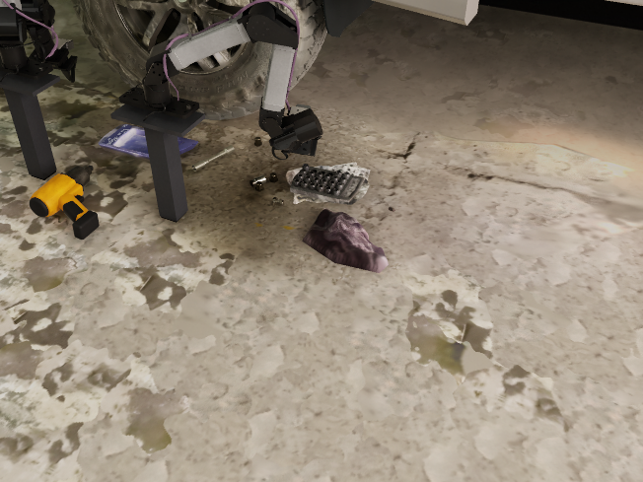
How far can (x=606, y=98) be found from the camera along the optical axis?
256.6cm

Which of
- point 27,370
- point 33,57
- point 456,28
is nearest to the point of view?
point 27,370

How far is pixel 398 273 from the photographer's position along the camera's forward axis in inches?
73.20

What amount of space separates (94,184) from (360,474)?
1.212 m

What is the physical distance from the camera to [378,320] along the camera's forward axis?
5.680ft

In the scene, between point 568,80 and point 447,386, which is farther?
point 568,80

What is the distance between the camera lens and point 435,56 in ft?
9.239

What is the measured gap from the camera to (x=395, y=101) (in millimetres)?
2547

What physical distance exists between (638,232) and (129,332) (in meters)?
1.352

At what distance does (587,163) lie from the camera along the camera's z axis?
224.8 cm

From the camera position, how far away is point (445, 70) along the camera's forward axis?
2.727 meters

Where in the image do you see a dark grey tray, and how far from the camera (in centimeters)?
(321, 194), 208.6 centimeters

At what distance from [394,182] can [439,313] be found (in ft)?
1.792

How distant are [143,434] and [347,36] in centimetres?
195.1

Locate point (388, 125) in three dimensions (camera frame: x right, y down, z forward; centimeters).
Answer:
(21.9, -37.9, 241.9)

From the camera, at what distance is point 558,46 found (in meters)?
2.887

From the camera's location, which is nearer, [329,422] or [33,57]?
[329,422]

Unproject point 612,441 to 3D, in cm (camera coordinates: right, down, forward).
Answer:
(58.5, 40.2, 147.0)

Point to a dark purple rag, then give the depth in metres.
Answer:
(336, 245), 1.910 metres
